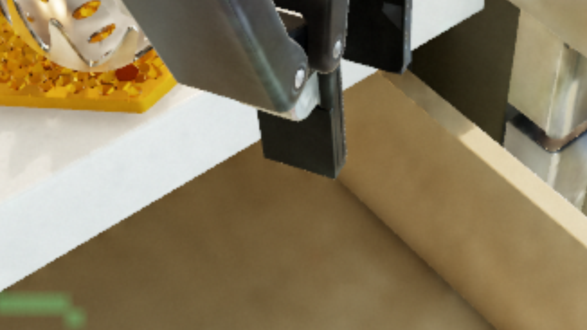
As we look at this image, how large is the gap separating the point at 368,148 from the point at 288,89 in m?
0.31

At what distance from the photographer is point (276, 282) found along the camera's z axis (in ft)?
1.73

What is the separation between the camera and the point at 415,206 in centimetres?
50.4

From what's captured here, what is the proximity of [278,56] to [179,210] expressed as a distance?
369 mm

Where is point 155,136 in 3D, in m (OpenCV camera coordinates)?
(-0.047, -0.010, 0.354)

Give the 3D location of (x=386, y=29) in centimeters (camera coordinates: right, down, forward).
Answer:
(2.6, -3.7, 27.9)

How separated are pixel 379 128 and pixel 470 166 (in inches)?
2.72

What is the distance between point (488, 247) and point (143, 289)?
0.18 m

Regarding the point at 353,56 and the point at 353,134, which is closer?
the point at 353,56

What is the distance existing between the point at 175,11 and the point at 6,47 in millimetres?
197

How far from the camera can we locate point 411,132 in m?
0.47

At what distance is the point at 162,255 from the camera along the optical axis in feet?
1.78

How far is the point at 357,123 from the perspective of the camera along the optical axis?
51.1cm

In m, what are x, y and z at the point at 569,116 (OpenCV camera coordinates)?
(0.125, -0.022, 0.449)

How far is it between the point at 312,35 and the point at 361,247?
1.063 ft

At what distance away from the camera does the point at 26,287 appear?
0.54 metres

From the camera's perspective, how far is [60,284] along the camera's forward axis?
21.08 inches

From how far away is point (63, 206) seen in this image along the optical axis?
1.139 feet

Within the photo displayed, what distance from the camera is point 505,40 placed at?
45.3cm
